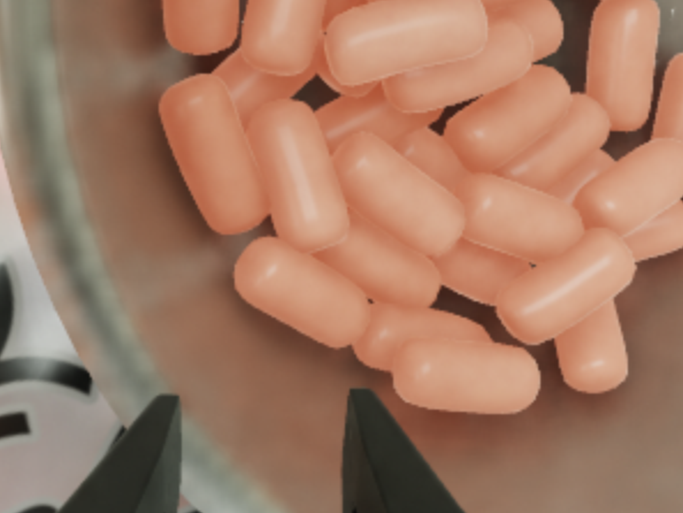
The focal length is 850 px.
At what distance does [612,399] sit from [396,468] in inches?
6.86

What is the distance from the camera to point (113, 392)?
0.137 meters

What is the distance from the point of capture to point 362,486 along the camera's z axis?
0.094m

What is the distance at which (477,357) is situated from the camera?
22.1cm

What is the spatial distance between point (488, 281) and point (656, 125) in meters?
0.076

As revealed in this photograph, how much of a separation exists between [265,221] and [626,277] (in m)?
0.100

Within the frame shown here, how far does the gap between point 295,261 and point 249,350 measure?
0.026 meters

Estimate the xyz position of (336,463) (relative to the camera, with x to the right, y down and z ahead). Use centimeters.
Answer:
(-0.1, 4.5, 18.9)

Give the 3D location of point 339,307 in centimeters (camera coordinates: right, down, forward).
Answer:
(-0.1, 1.3, 21.7)

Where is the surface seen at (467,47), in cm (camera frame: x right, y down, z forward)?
(3.0, -5.1, 20.6)

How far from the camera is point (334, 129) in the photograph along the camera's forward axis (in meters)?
0.223

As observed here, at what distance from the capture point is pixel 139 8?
18.8 cm

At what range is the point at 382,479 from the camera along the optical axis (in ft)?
0.280

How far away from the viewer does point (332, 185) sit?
0.211 meters

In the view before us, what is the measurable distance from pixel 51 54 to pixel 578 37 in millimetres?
183

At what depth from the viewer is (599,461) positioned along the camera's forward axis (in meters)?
0.229

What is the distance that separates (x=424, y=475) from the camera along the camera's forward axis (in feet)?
0.286
